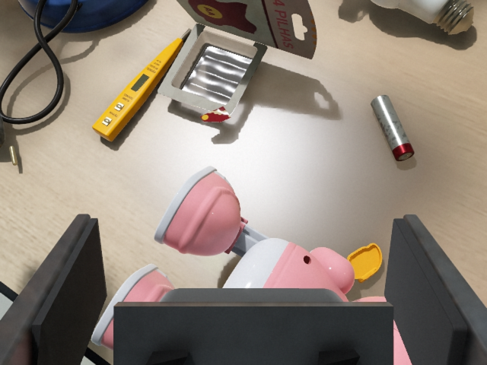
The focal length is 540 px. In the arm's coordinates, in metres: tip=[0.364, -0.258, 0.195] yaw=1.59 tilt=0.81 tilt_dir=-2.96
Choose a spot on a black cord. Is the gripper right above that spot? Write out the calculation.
Black cord: pixel (51, 55)
Where the gripper would land: (280, 306)
Gap right in the picture ≈ -0.196 m
Gap up in the picture ≈ 0.227 m
Picture right, in the arm's axes = (cos(yaw), sin(yaw)) = (cos(1.59), sin(1.59)) = (-0.019, 1.000)
Picture up, in the arm's axes = (-sin(yaw), cos(yaw)) = (-1.000, -0.019)
Move = gap right × picture right + gap up × picture up = -0.196 × (-0.019, 1.000) + 0.227 × (-1.000, -0.019) = (-0.223, -0.200) m
Goal = tip + move = (0.364, -0.258) + (-0.223, -0.200) = (0.141, -0.458) m
Distance to move = √((-0.223)² + (-0.200)²) = 0.300 m
Lined up (within 0.02 m)? 0.300 ≥ 0.02, so no
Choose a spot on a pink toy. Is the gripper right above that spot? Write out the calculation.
Pink toy: pixel (190, 230)
Where the gripper would land: (280, 306)
Gap right in the picture ≈ -0.042 m
Gap up in the picture ≈ 0.037 m
Picture right, in the arm's axes = (cos(yaw), sin(yaw)) = (cos(1.59), sin(1.59)) = (-0.019, 1.000)
Picture up, in the arm's axes = (-sin(yaw), cos(yaw)) = (-1.000, -0.019)
Move = gap right × picture right + gap up × picture up = -0.042 × (-0.019, 1.000) + 0.037 × (-1.000, -0.019) = (-0.036, -0.043) m
Goal = tip + move = (0.364, -0.258) + (-0.036, -0.043) = (0.328, -0.301) m
Distance to move = √((-0.036)² + (-0.043)²) = 0.056 m
Lined up (within 0.02 m)? 0.056 ≥ 0.02, so no
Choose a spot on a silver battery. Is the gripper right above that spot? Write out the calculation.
Silver battery: pixel (401, 146)
Where the gripper would land: (280, 306)
Gap right in the picture ≈ 0.078 m
Gap up in the picture ≈ 0.124 m
Picture right, in the arm's axes = (cos(yaw), sin(yaw)) = (cos(1.59), sin(1.59)) = (-0.019, 1.000)
Picture up, in the arm's axes = (-sin(yaw), cos(yaw)) = (-1.000, -0.019)
Move = gap right × picture right + gap up × picture up = 0.078 × (-0.019, 1.000) + 0.124 × (-1.000, -0.019) = (-0.125, 0.076) m
Goal = tip + move = (0.364, -0.258) + (-0.125, 0.076) = (0.239, -0.182) m
Distance to move = √((-0.125)² + 0.076²) = 0.146 m
Lined up (within 0.02 m)? 0.146 ≥ 0.02, so no
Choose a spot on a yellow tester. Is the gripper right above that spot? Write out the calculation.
Yellow tester: pixel (113, 115)
Where the gripper would land: (280, 306)
Gap right in the picture ≈ -0.139 m
Gap up in the picture ≈ 0.169 m
Picture right, in the arm's axes = (cos(yaw), sin(yaw)) = (cos(1.59), sin(1.59)) = (-0.019, 1.000)
Picture up, in the arm's axes = (-sin(yaw), cos(yaw)) = (-1.000, -0.019)
Move = gap right × picture right + gap up × picture up = -0.139 × (-0.019, 1.000) + 0.169 × (-1.000, -0.019) = (-0.166, -0.142) m
Goal = tip + move = (0.364, -0.258) + (-0.166, -0.142) = (0.198, -0.400) m
Distance to move = √((-0.166)² + (-0.142)²) = 0.218 m
Lined up (within 0.02 m)? 0.218 ≥ 0.02, so no
